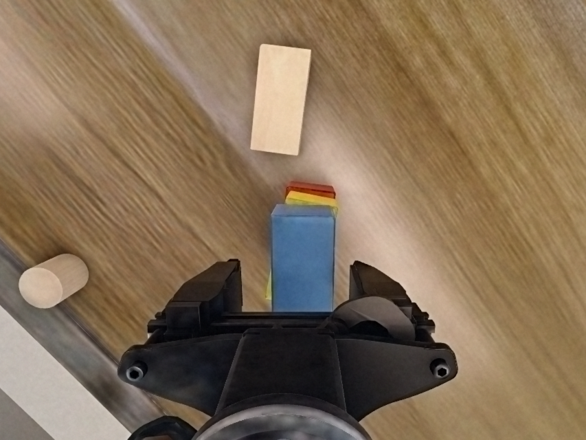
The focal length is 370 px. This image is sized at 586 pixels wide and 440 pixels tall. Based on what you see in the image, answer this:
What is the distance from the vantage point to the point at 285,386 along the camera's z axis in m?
0.086

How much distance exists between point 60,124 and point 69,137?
1.0cm

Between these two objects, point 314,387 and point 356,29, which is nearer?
point 314,387

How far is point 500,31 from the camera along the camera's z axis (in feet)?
0.755

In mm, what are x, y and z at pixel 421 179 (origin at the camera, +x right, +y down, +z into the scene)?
(89, -28, 253)

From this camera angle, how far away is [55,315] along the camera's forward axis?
285mm

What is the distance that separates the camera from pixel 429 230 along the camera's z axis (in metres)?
0.260

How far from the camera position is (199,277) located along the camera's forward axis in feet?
0.491

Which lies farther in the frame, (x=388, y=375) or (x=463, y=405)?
(x=463, y=405)

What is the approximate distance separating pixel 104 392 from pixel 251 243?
0.559 feet

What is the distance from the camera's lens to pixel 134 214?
0.882ft

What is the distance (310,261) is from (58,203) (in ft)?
0.660

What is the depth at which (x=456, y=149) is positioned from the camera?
24.7 cm

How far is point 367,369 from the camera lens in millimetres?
112

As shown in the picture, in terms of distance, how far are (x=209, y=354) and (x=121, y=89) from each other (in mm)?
207

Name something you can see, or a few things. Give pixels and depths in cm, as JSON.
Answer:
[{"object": "blue block", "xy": [293, 280], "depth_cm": 17.8}, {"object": "light wooden cylinder", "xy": [66, 269], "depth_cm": 25.9}, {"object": "light wooden block", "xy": [272, 124], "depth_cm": 22.1}, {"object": "yellow block", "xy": [307, 200], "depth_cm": 20.3}]

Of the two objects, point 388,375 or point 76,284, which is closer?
point 388,375

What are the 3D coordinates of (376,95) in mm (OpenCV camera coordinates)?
(55, -82, 242)
